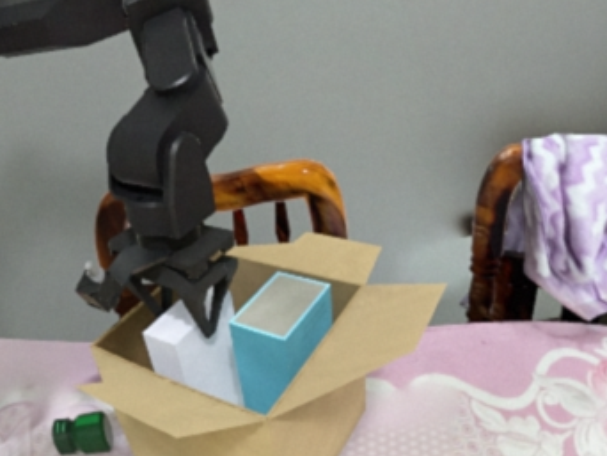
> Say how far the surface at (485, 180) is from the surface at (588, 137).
16.8 centimeters.
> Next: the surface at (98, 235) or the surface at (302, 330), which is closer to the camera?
The surface at (302, 330).
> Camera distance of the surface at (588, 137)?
72.5 centimeters.
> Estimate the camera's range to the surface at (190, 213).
45.1 centimeters.
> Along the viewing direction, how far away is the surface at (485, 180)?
75.8 centimeters.
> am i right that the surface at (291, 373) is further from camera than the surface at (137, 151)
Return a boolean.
True
